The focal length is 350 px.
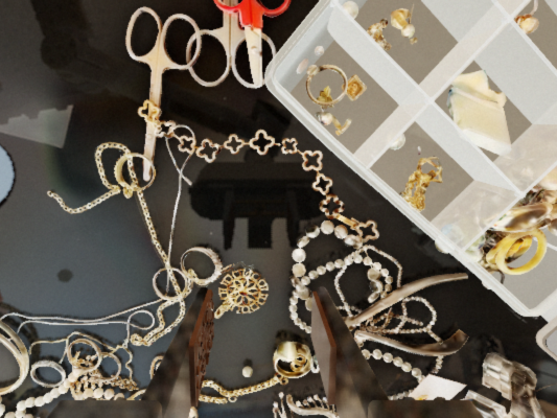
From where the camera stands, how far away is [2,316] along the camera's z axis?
22.9cm

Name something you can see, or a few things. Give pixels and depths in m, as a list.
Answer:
- gold medallion pendant (244, 289): 0.231 m
- small steel scissors (156, 54): 0.190 m
- gold ring (292, 352): 0.234 m
- long gold chain (111, 192): 0.209 m
- thick gold chain (252, 389): 0.252 m
- curved beige rod (421, 282): 0.232 m

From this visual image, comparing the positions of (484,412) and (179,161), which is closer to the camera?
(179,161)

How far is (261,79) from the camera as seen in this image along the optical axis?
0.20 metres

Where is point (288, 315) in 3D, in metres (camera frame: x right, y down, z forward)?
(0.007, 0.072, 0.240)

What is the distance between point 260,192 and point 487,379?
204 millimetres

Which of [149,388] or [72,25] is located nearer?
[149,388]

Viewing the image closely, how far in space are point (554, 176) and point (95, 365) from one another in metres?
0.30

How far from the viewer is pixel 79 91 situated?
195 mm

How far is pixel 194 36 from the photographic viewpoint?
0.19m

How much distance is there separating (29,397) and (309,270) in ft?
0.73

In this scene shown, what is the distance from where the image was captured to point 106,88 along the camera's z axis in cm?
19.6

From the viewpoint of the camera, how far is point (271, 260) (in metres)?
0.23

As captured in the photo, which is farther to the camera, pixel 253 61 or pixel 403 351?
pixel 403 351

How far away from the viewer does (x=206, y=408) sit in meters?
0.26

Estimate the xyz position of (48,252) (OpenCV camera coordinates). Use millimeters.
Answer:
(-148, 28, 219)

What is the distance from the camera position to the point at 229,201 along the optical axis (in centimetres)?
21.7

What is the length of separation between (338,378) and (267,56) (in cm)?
16.4
